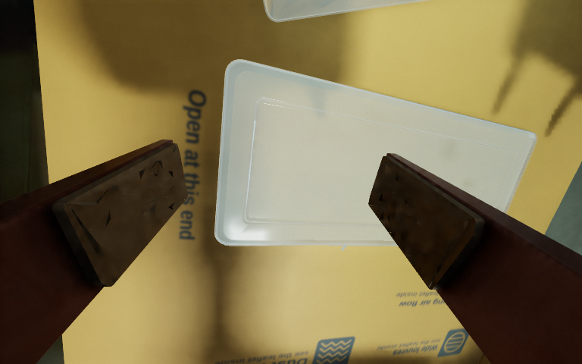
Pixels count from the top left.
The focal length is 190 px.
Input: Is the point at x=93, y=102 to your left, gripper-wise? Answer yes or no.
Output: Yes
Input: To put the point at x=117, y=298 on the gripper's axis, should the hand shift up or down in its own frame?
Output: Down
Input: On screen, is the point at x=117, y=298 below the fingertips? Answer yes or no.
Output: Yes
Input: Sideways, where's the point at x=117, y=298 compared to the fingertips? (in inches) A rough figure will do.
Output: 5 in left
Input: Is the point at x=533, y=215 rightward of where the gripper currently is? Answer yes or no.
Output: Yes
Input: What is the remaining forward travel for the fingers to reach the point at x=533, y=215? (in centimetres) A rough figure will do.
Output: 10 cm
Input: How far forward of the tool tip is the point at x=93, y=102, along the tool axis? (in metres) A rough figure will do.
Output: 0.05 m
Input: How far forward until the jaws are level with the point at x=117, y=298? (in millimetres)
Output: 19 mm
